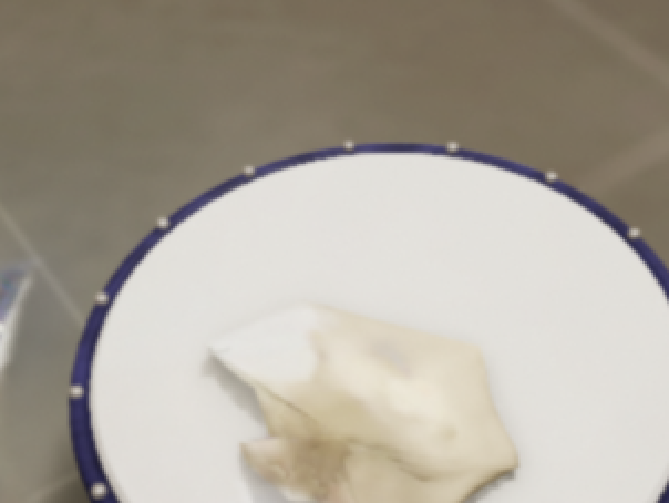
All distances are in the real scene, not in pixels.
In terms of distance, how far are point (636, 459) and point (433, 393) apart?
0.127 m

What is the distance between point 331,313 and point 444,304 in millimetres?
80

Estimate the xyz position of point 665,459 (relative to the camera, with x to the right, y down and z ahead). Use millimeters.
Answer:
(197, 124, 772)

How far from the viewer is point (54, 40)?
132.9 cm

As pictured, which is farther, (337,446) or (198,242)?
(198,242)

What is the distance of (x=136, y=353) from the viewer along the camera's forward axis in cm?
84.8

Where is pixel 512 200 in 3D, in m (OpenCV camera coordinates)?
(0.128, -0.036, 0.925)

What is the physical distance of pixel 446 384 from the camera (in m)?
0.788

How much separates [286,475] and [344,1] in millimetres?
732

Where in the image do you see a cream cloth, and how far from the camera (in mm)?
(324,399), 771 mm

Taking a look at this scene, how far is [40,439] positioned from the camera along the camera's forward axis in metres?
0.992

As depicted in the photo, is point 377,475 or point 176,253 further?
point 176,253

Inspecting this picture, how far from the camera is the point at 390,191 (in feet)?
3.076

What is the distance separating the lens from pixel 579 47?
1.279 meters

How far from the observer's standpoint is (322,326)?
822 mm

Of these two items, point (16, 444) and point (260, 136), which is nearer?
point (16, 444)

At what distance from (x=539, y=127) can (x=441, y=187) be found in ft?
0.969

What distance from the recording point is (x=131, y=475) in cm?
78.4
